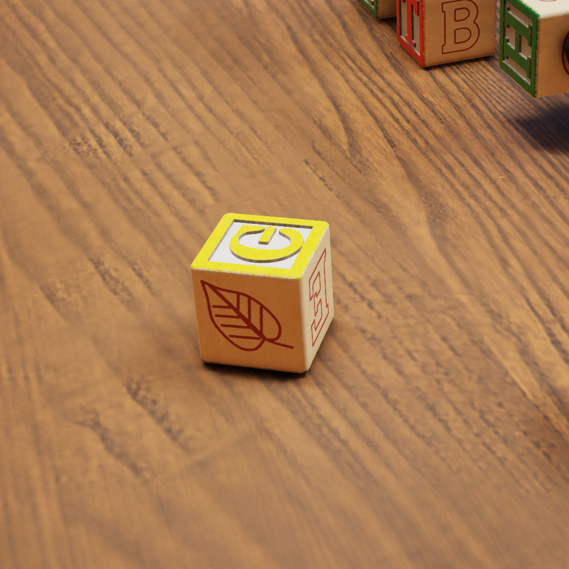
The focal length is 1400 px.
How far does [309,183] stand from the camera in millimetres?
459

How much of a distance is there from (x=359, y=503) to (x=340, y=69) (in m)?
0.252

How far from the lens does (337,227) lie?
433mm

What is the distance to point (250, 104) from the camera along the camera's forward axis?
514 millimetres

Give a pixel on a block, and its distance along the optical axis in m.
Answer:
(249,306), 0.358 m

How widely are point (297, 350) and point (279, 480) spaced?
0.140 ft

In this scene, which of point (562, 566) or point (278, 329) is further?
point (278, 329)

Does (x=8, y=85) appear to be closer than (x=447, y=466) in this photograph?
No

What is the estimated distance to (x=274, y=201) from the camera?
1.475 feet

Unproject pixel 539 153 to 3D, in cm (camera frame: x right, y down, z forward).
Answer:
(8.5, -4.4, 46.7)

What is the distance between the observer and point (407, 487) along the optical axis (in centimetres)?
32.6

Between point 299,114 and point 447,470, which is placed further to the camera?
point 299,114

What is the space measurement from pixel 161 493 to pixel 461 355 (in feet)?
0.298

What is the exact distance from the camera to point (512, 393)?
35.5 centimetres

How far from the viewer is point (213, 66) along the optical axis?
0.547 metres

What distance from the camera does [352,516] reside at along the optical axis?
1.045 feet

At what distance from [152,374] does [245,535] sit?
7.0 cm

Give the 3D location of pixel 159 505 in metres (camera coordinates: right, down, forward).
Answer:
(-0.029, 0.052, 0.326)
